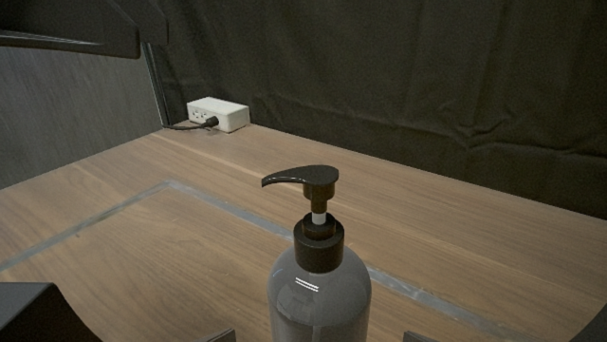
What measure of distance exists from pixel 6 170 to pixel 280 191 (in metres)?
1.664

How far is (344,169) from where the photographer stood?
1.974ft

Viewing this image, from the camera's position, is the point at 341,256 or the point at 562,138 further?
the point at 562,138

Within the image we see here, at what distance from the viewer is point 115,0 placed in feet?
0.489

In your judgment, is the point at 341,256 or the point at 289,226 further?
the point at 289,226

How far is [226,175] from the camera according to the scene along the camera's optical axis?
59.4 cm

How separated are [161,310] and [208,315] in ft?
0.170

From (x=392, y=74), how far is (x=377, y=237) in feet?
0.913

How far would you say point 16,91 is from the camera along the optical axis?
4.908 ft

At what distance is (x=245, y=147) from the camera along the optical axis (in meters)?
0.689

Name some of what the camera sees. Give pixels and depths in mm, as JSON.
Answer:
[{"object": "white power outlet box", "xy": [221, 114], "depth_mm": 734}]

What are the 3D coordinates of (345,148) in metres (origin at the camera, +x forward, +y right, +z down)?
(0.674, 0.085, -0.045)

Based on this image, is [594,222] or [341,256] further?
[594,222]

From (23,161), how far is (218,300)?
174.9 cm

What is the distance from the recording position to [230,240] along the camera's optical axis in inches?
17.51

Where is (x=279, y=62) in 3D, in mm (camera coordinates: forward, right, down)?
(669, -48, -217)

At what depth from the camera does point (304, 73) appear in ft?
2.116

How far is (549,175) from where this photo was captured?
497 mm
